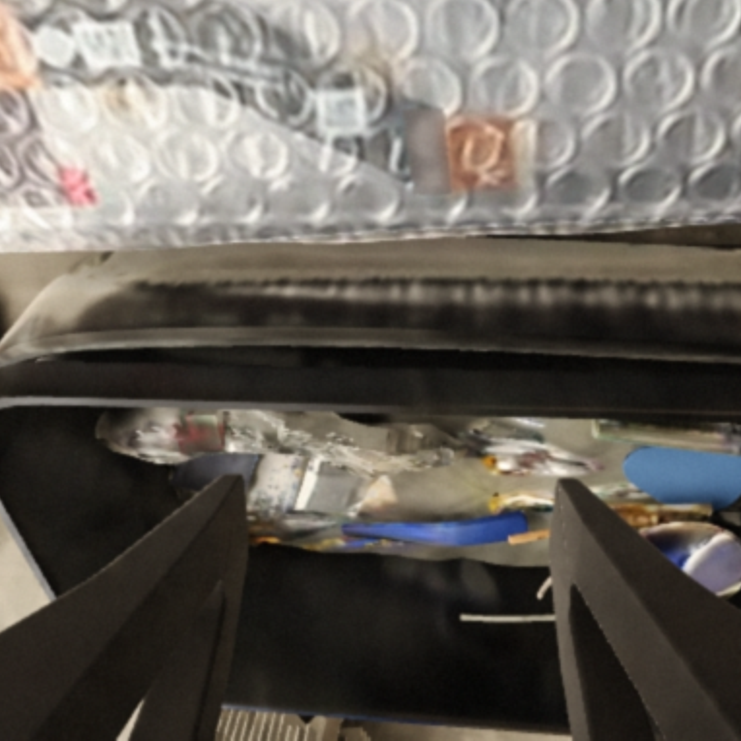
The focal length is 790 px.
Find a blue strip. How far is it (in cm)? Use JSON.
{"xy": [445, 530], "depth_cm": 20.4}
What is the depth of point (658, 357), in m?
0.138
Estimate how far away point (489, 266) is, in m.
0.154
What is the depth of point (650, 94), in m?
0.126
